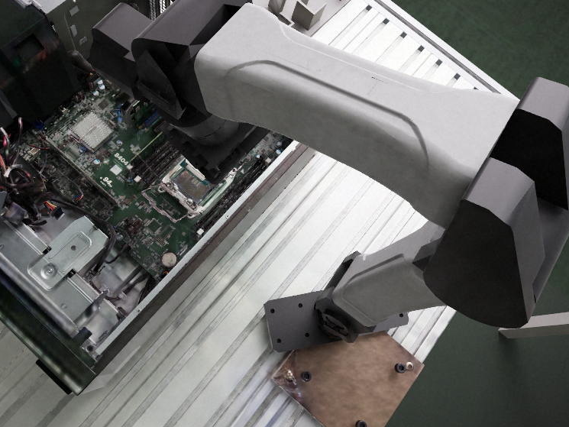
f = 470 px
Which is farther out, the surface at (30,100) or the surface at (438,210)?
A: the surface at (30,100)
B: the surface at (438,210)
A: the surface at (30,100)

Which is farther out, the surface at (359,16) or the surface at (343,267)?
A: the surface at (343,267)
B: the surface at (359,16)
B: the surface at (359,16)

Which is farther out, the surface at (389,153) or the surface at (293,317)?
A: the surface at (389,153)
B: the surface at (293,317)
B: the surface at (293,317)

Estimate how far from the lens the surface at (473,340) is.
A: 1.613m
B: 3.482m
A: 1.613m

